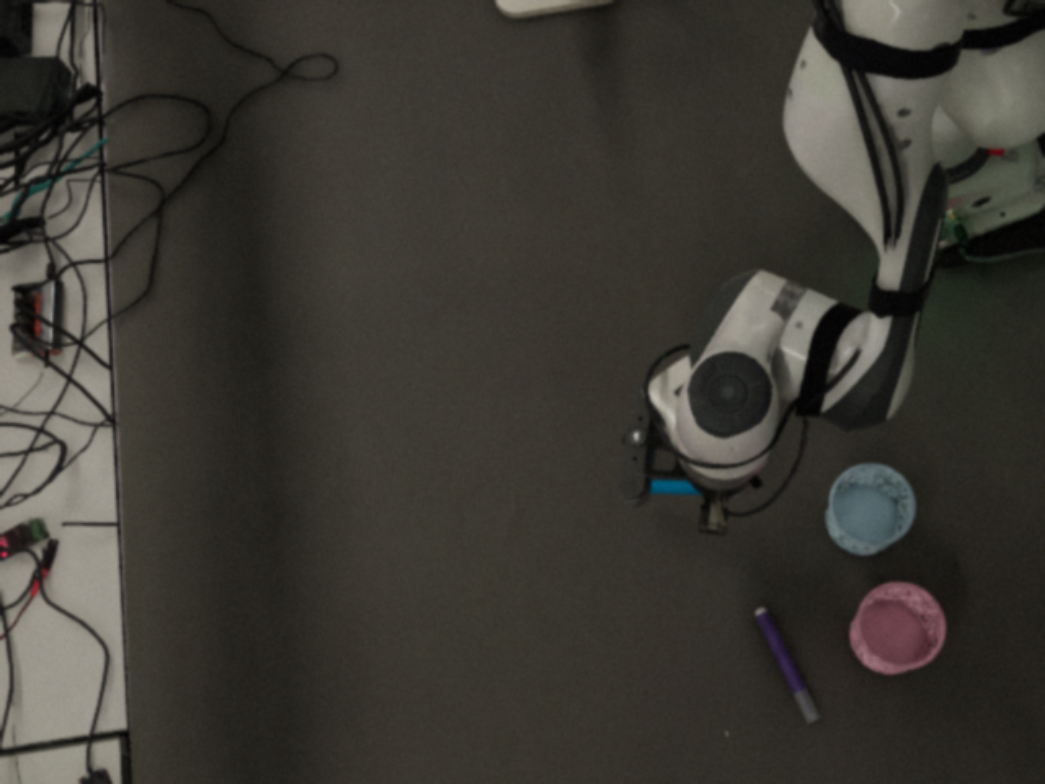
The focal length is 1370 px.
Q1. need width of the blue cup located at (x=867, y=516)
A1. That'd be about 0.09 m.

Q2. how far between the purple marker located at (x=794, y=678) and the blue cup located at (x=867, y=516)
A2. I get 0.20 m.

